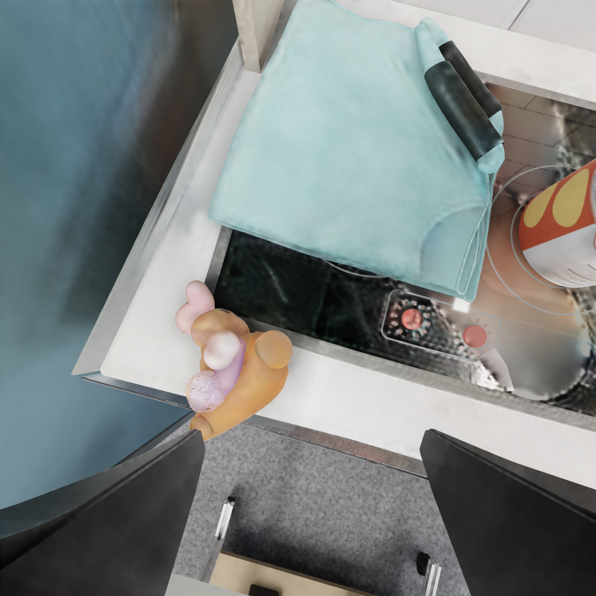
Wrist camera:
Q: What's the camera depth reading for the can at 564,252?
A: Maybe 18.2 centimetres.
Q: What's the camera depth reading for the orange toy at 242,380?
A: Maybe 17.3 centimetres.
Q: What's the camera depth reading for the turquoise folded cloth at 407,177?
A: Maybe 19.8 centimetres.
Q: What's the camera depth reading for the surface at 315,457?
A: Maybe 81.6 centimetres.
